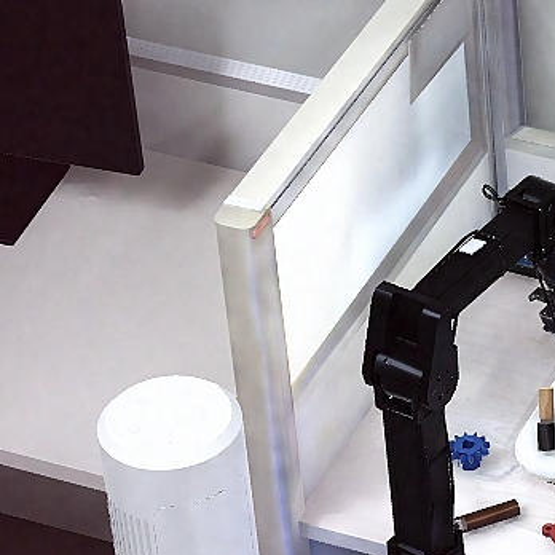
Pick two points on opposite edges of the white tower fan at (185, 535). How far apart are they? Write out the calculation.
Physical size ~ 15.2 cm
Edges: (113, 545), (256, 527)
Size in pixels = sqrt((256 - 113)**2 + (545 - 527)**2) = 144 px
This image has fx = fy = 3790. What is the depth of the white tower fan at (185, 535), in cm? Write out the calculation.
Depth = focal length * physical size / size in pixels = 3790 * 15.2 / 144 = 400.1 cm
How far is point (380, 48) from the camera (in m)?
4.337
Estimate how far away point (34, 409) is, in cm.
453.8
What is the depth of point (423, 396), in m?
3.916
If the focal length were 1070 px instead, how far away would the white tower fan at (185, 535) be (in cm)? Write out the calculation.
Depth = focal length * physical size / size in pixels = 1070 * 15.2 / 144 = 112.9 cm
